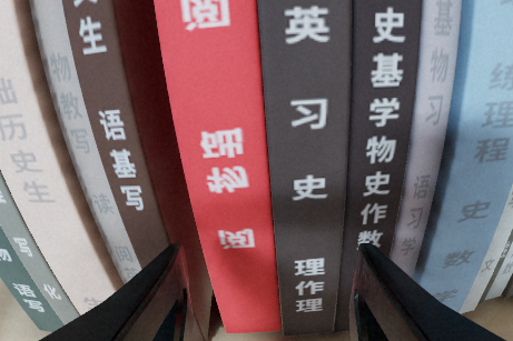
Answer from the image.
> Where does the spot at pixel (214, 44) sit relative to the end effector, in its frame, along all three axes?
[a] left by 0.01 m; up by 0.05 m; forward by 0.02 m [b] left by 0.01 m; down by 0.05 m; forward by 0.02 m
a
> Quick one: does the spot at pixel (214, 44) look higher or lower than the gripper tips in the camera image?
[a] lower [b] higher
b
